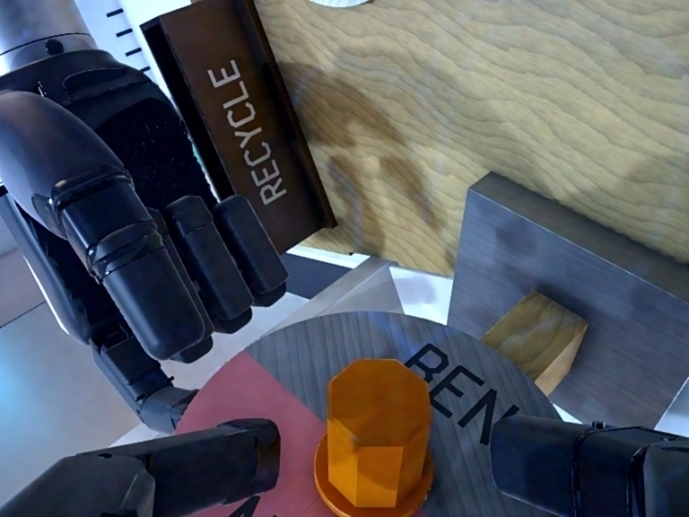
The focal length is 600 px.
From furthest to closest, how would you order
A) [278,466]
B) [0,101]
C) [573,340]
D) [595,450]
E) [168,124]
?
[168,124] → [573,340] → [0,101] → [278,466] → [595,450]

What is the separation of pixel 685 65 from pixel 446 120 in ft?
0.31

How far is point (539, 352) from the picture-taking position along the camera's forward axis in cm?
21.1

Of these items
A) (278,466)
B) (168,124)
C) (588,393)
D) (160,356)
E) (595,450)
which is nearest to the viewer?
(595,450)

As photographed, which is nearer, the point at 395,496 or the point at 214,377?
the point at 395,496

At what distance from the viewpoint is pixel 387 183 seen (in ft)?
0.96

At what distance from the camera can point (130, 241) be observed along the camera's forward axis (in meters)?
0.17

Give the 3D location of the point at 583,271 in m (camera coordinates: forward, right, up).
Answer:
(0.211, 0.084, -0.005)

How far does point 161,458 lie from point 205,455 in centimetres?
1.1

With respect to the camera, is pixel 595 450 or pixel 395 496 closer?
pixel 595 450

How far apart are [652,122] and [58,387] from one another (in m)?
0.47

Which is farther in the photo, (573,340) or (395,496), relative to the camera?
(573,340)

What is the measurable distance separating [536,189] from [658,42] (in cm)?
7.0

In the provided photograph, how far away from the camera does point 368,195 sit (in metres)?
0.31

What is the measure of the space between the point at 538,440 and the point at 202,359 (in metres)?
0.35

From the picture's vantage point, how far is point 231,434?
0.432 feet

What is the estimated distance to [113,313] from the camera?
253mm

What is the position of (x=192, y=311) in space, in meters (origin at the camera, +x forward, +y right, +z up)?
(0.173, -0.044, -0.015)

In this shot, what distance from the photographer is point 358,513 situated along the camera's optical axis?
0.15 metres

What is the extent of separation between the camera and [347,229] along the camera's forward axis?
34.0 centimetres

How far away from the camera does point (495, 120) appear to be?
226mm

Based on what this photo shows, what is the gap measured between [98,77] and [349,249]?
0.534 ft

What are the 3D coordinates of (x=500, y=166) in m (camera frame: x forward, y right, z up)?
(0.236, 0.061, 0.036)
